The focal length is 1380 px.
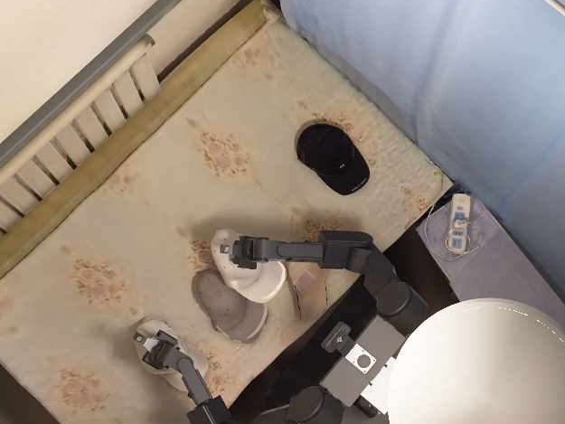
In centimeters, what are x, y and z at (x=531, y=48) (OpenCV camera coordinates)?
(57.4, -37.8, 318.8)

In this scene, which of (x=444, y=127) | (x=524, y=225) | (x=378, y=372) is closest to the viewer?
(x=378, y=372)

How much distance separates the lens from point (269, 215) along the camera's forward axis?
186.12 inches

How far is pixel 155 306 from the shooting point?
4.68m

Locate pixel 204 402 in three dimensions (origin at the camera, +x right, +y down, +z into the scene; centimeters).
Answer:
(-23.8, 58.3, 421.8)

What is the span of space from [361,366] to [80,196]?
130.7cm

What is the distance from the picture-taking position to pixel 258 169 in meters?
4.75

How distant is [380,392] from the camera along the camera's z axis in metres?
4.09

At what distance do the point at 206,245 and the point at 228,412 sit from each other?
69.7 centimetres

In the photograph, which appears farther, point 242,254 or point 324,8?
point 242,254

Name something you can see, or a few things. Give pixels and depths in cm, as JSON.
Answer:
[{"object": "white power strip", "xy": [459, 236], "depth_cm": 469.9}, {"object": "black cap", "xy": [343, 155], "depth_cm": 466.4}]

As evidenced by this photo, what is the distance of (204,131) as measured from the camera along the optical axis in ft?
15.68

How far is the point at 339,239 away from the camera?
431.5 cm

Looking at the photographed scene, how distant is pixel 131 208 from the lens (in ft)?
15.54

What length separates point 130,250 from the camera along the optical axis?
471.3 cm

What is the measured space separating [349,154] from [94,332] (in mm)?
1054

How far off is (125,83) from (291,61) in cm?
65.8

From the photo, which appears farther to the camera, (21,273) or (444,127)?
(21,273)
